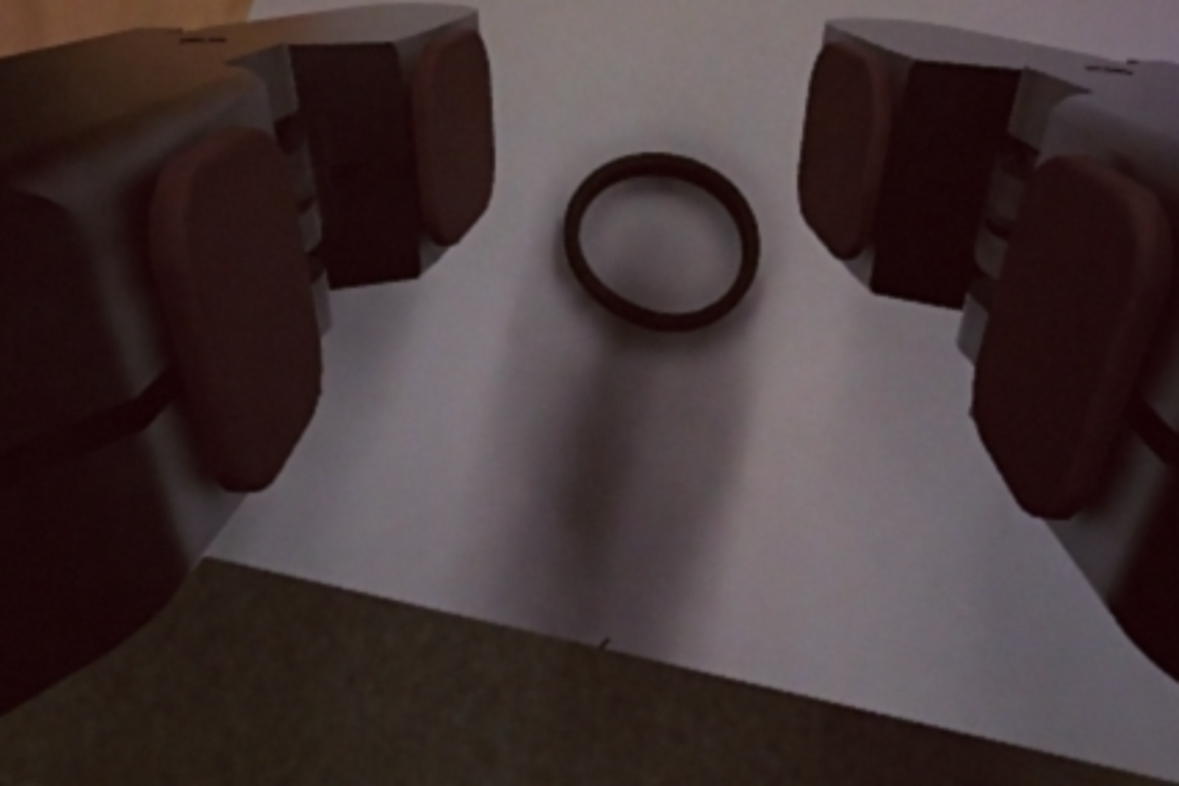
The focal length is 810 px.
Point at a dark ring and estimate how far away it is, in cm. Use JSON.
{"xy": [737, 211], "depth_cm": 19.2}
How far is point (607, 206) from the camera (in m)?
0.20
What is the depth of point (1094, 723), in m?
0.18
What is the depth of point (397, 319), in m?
0.19
